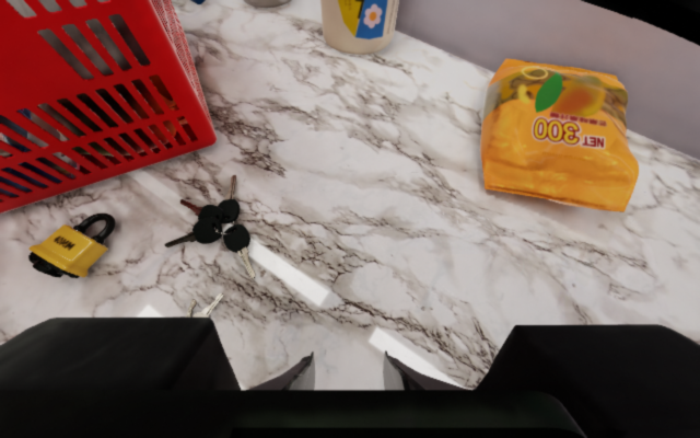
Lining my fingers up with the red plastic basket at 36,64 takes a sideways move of nine inches left.
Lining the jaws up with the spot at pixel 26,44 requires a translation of nine inches left and six inches up.
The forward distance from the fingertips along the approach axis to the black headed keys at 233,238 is six inches.
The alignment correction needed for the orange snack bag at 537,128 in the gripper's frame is eight inches right and three inches up.
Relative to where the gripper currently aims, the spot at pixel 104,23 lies seven inches left and six inches up.
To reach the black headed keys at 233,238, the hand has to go left.
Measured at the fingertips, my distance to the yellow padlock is twelve inches.
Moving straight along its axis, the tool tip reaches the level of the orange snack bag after eight inches.
